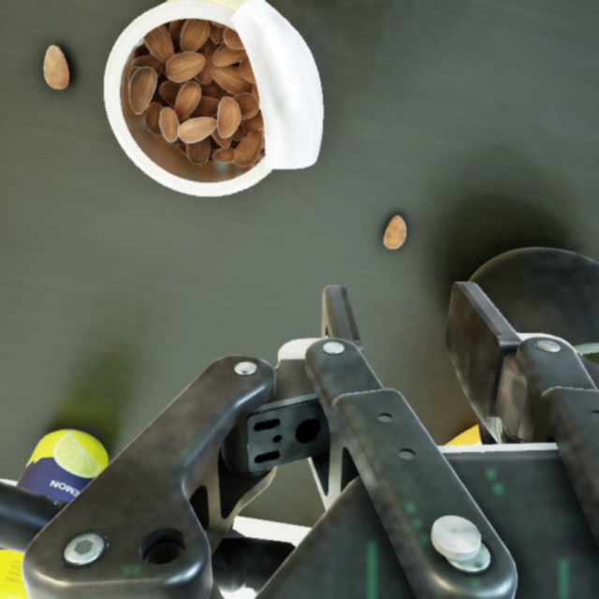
What's the as-the-crow-flies distance from the point at 243,192 to the almond can at pixel 211,98? No need to be exact.
Roughly 7 centimetres
How far does the camera sit from the point at 403,45? No need to be exact.
Roughly 29 centimetres
Looking at this photo, what's the depth of the almond can at pixel 211,98? No need to be exact.
Roughly 28 centimetres
Has the point at 96,452 got more than 70 centimetres of space between it and the camera? (yes/no)
No
